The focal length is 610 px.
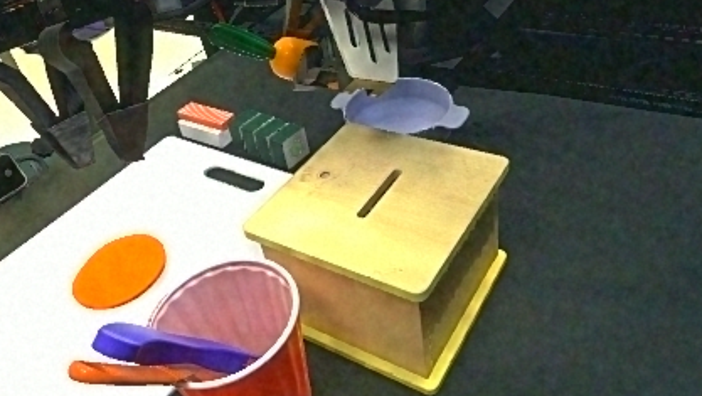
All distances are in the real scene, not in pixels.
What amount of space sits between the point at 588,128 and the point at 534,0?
0.31m

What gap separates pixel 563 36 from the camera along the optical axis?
822 millimetres

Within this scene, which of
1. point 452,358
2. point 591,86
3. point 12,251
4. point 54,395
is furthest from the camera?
point 591,86

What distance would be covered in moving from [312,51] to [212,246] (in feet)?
0.76

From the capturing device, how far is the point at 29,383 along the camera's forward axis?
49.8 centimetres

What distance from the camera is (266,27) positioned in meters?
0.99

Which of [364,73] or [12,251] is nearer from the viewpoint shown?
[364,73]

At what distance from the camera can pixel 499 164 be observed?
0.46 meters

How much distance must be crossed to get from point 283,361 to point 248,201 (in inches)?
11.20

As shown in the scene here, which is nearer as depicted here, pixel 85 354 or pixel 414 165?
pixel 414 165

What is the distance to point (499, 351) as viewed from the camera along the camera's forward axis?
18.19 inches

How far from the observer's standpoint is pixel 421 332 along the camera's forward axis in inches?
16.20

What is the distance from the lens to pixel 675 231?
525 millimetres

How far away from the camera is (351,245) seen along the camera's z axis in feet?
1.36

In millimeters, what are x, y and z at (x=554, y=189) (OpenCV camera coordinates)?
(197, -9, 588)

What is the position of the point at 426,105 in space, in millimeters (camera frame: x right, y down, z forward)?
(88, -108, 695)

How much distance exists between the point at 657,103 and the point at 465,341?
378 millimetres
